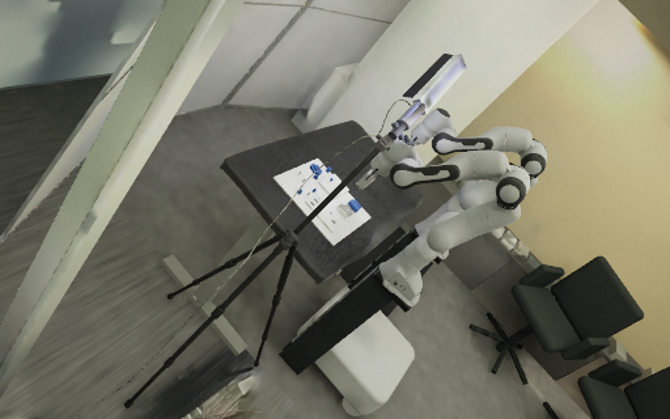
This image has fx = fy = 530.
camera-to-light stand at pixel x=439, y=85 distance: 1.91 m
nearer item, point x=295, y=140 vs the black office chair at pixel x=529, y=307: point x=295, y=140
front-most of point x=149, y=290, point x=64, y=147: point x=64, y=147
